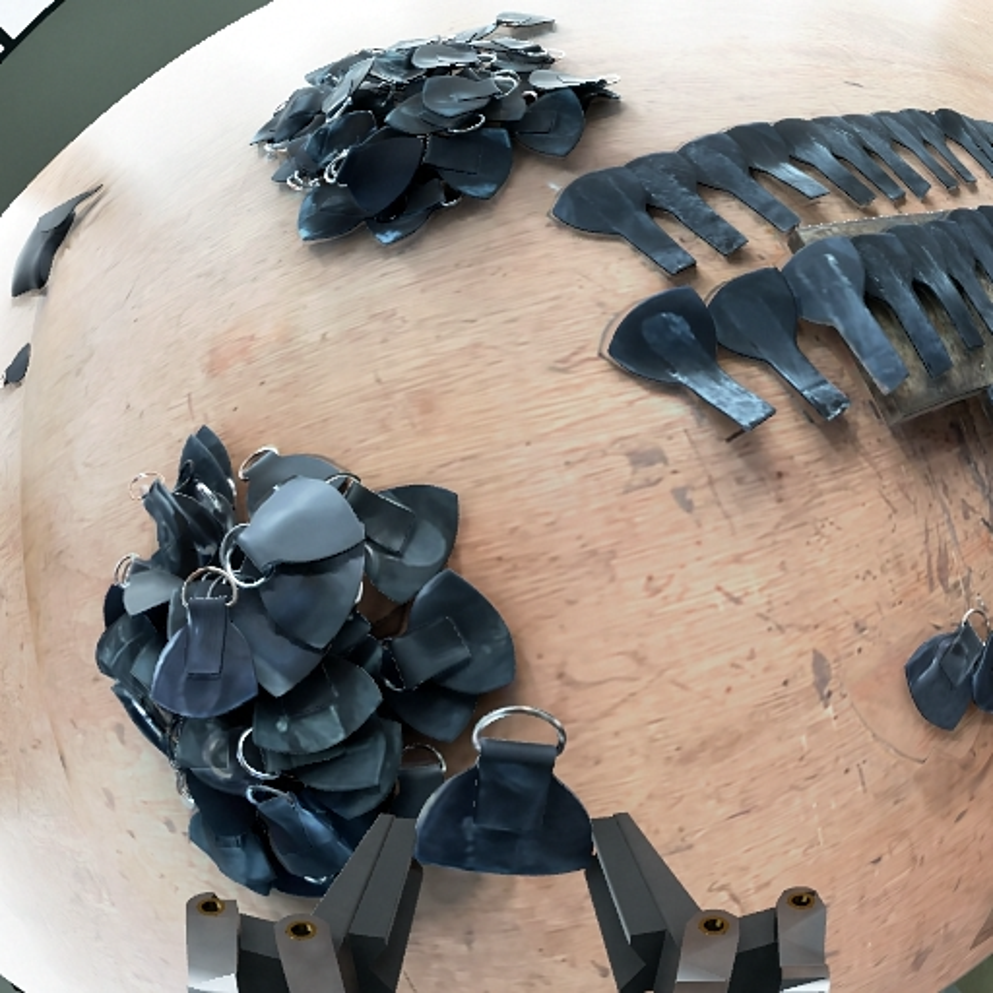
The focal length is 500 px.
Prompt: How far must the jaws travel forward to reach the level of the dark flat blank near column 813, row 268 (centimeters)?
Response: 4.3 centimetres

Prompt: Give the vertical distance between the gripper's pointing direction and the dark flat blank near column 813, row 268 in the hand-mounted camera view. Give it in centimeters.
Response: Up: 22.3 centimetres

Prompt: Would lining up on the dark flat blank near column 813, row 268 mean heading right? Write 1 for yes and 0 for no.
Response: 1

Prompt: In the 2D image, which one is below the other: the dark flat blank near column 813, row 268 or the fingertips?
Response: The fingertips

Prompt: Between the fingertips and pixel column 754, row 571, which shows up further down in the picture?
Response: The fingertips

